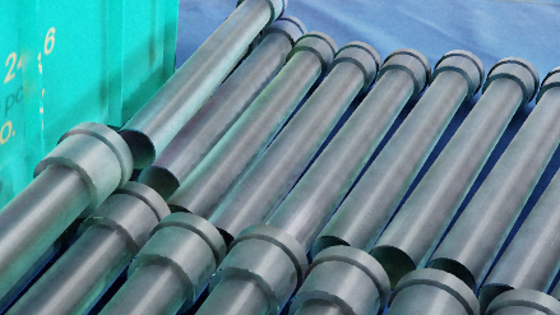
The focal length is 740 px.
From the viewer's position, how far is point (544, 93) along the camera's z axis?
49.2 cm

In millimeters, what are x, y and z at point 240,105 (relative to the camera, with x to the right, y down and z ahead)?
(-25, -33, 465)

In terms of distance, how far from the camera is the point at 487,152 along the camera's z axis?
16.40 inches

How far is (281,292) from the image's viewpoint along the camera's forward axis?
294 millimetres

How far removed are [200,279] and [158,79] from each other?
23.7 cm

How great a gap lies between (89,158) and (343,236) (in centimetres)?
11.4

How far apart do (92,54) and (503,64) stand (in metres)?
0.274

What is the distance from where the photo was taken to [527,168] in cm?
38.6

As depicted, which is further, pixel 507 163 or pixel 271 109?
pixel 271 109

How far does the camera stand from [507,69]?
0.494 meters

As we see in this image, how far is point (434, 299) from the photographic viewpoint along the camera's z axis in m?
0.275

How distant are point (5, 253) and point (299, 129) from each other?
0.629ft

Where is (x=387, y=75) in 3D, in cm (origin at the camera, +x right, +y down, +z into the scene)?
(7.1, -5.4, 49.2)

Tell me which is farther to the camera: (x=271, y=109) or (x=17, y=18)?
(x=271, y=109)

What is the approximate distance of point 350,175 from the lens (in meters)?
0.388

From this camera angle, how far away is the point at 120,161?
0.331m

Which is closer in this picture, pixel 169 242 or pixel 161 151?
pixel 169 242
